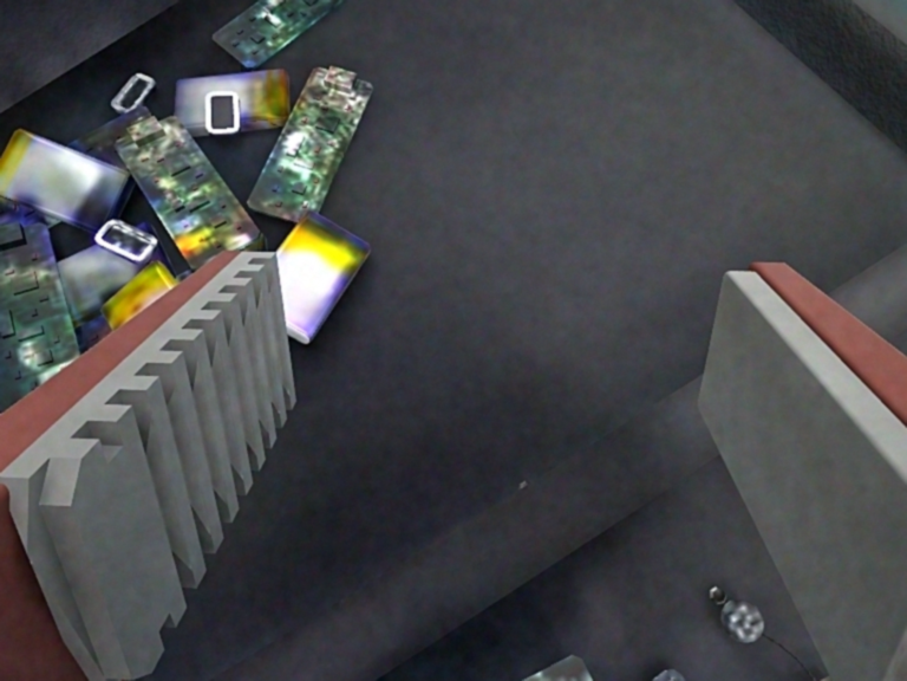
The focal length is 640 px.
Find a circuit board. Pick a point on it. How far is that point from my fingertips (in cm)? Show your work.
Where the fingertips would meet: pixel (494, 334), depth ≈ 7.7 cm
Circuit board: pixel (191, 215), depth ≈ 16.0 cm
Forward = object depth − fingertip depth = 16.0 − 7.7 = 8.3 cm
Right of the fingertips ≈ -7.0 cm
Down from the fingertips ≈ -3.0 cm
Total distance = √(forward² + right² + down²) = √(8.3² + (-7.0)² + (-3.0)²) = 11.3 cm
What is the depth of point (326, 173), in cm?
17.5
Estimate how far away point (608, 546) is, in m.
0.138
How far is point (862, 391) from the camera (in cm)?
4.8
